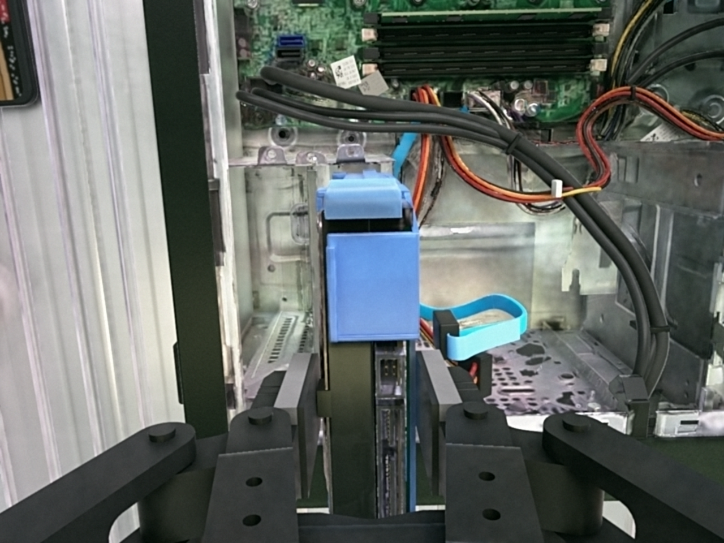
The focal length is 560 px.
**What margin of depth does the green memory module at (x=582, y=13) have over the blue looped strip at (x=443, y=340)?**
My estimate is 4.5 inches.

**What margin of depth does the surface at (x=319, y=199) have over the surface at (x=660, y=503)?**
My estimate is 3.1 inches.

**What margin of depth does the surface at (x=123, y=124) have over the disk at (x=370, y=249)?**
My estimate is 10.5 inches.

